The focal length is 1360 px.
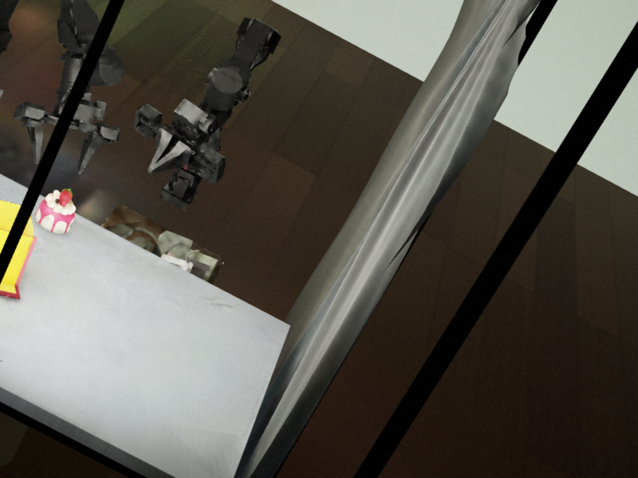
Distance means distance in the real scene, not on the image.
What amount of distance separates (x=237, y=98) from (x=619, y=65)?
134.1 cm

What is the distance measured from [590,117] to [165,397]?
3.751 feet

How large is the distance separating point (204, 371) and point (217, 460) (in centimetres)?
23.0

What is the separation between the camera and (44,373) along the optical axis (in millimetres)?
2098

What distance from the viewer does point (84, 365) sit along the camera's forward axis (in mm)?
2162

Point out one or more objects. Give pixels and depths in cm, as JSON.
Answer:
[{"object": "strawberry cake", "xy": [63, 209], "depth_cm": 245.1}]

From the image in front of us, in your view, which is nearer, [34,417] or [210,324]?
[34,417]

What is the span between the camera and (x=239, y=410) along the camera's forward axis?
2.261m

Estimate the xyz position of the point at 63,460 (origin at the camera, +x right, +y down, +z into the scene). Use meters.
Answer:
(-0.561, 0.485, 2.977)

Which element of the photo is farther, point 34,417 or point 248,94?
point 248,94

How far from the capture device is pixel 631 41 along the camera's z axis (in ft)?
3.935

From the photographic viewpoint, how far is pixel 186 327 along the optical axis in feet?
7.880

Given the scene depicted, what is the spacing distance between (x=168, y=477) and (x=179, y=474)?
1.8 cm

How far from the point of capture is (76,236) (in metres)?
2.487

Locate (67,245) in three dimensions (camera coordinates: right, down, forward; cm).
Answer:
(-45.2, 1.1, 244.8)

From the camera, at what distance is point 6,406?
207.9 cm

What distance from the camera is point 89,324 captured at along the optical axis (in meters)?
2.267

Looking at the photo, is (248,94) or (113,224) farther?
(113,224)
